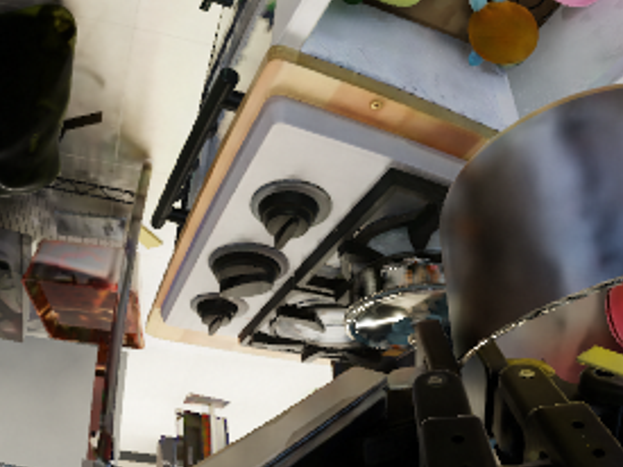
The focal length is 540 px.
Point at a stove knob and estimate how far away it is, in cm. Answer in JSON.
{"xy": [236, 270], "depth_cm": 36.2}
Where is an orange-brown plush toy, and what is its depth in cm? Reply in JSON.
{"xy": [515, 39], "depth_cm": 30.2}
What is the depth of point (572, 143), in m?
0.129
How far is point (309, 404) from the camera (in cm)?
10.6
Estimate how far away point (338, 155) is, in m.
0.287
